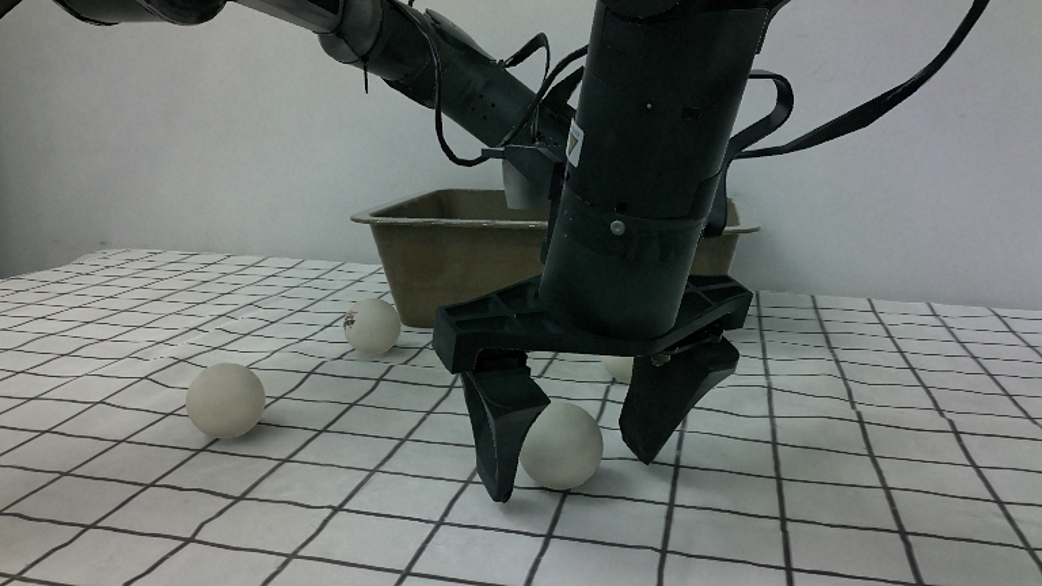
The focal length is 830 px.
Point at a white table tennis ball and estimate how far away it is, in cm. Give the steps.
Location: (361, 330)
Endpoints: (343, 326), (401, 326)
Span in the image = 401 − 343 = 58 px
Actual span ≈ 4.0 cm
Distance = focal length × actual span / span in the image = 830 × 4.0 / 58 = 57.2 cm
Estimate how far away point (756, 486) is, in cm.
39.1
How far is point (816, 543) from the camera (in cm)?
34.2
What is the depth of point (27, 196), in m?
1.05
